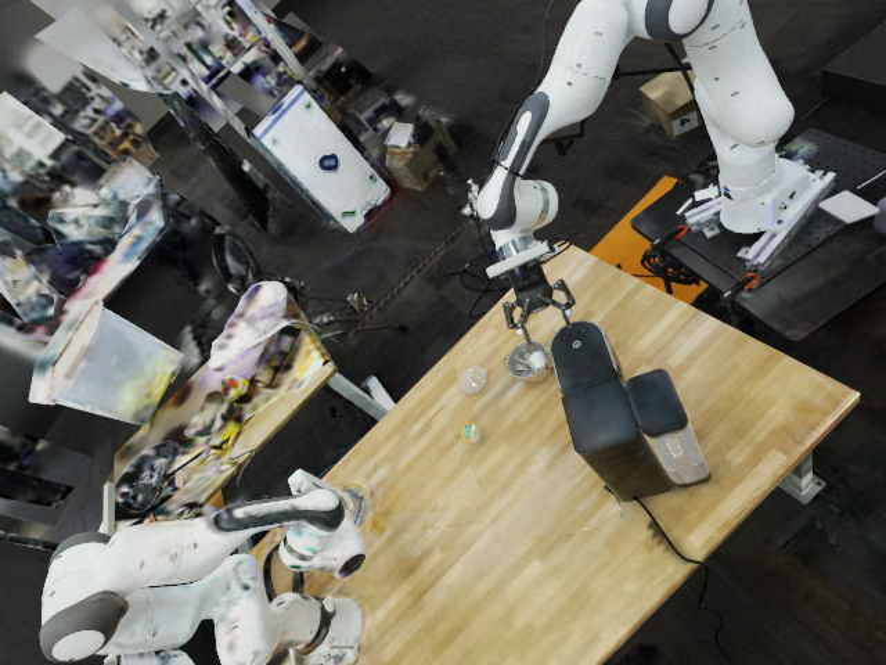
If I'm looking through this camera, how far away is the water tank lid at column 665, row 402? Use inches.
Depth: 34.4in.
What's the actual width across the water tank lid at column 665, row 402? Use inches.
I'd say 3.1in.
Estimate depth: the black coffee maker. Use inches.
About 36.9in from the camera.
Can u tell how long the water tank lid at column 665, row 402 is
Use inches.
I make the water tank lid at column 665, row 402 about 4.7in.
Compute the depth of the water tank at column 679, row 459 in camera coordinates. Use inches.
Estimated at 33.6in.
